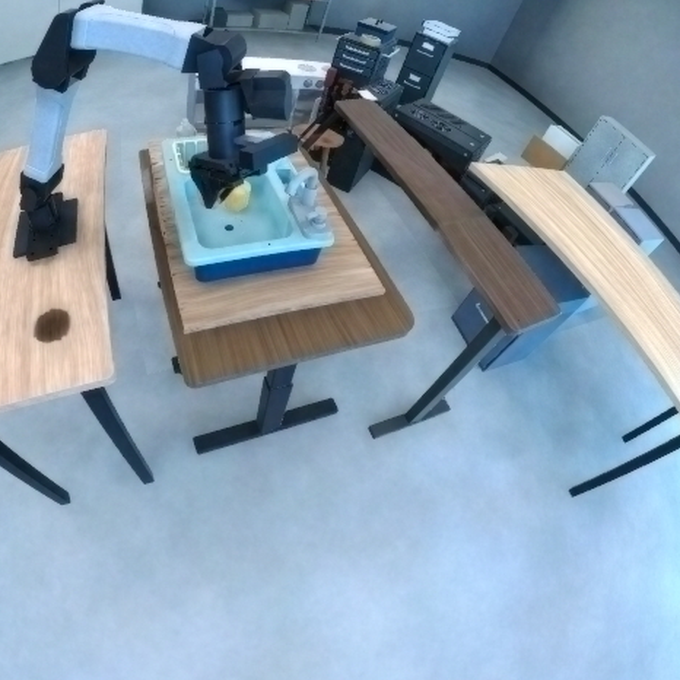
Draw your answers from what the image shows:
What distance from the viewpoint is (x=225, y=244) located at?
2.363 ft

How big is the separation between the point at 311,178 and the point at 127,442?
678 mm

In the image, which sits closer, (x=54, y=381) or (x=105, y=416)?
(x=54, y=381)

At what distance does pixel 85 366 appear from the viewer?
0.57m

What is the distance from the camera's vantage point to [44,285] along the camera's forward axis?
624mm

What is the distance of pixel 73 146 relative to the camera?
85.8 centimetres

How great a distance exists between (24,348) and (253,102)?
52.5cm

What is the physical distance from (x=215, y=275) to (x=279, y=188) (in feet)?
0.71

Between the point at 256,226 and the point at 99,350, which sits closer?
the point at 99,350

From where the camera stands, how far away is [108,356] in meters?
0.59

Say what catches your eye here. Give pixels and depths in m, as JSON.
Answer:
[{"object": "light blue toy sink", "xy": [257, 240], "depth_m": 0.746}]

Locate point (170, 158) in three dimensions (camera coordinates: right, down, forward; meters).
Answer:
(-0.349, -0.375, 0.745)

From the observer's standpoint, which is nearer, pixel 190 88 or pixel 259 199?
pixel 259 199

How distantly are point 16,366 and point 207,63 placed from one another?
1.758 ft

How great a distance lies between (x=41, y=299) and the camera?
607 millimetres

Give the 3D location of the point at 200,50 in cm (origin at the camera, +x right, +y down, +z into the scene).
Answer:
(-17.7, -36.5, 41.2)

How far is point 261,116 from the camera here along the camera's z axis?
0.49m

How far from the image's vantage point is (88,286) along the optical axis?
64.8cm
